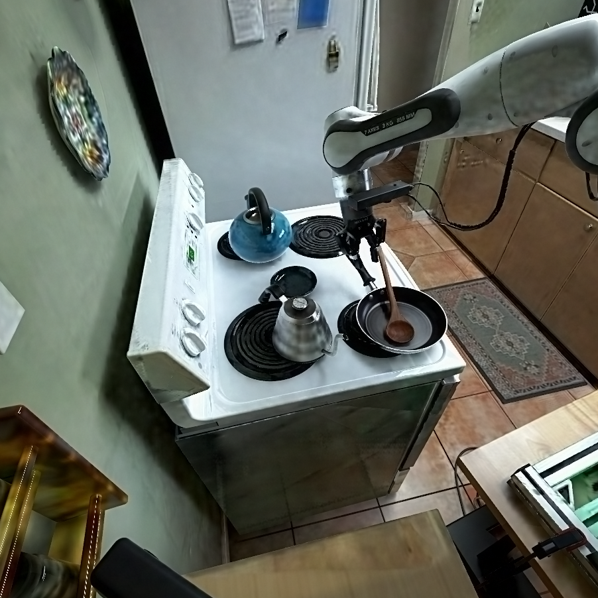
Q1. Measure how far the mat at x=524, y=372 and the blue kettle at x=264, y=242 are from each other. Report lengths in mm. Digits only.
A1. 1554

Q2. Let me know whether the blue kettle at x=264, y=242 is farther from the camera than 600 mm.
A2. yep

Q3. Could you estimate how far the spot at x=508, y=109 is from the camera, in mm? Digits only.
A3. 479

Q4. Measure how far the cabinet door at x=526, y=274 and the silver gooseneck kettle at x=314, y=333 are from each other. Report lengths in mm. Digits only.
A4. 1749

